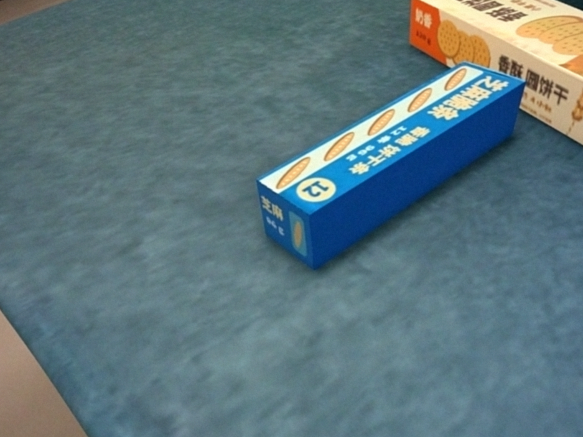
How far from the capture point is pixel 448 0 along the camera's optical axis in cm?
51.7

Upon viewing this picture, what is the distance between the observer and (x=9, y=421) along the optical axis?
1.124 meters

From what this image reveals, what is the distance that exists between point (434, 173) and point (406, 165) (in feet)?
0.124

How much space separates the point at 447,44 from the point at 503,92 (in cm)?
14.4

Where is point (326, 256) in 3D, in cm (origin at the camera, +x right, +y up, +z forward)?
(2.2, -2.4, 34.0)

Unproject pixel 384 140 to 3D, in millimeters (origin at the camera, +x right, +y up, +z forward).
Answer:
(60, 51, 357)

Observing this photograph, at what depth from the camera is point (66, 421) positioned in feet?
3.641

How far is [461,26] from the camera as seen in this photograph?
485 mm

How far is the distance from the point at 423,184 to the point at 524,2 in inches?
9.58

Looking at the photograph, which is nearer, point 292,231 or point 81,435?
point 292,231

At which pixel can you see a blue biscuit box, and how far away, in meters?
(310, 219), 0.312 meters

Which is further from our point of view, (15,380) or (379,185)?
(15,380)

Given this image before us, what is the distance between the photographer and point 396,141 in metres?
0.355

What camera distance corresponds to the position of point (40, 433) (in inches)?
43.13

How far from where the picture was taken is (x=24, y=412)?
3.726 ft

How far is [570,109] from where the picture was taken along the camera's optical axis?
1.334 ft

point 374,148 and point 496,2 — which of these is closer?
point 374,148

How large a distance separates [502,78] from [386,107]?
92mm
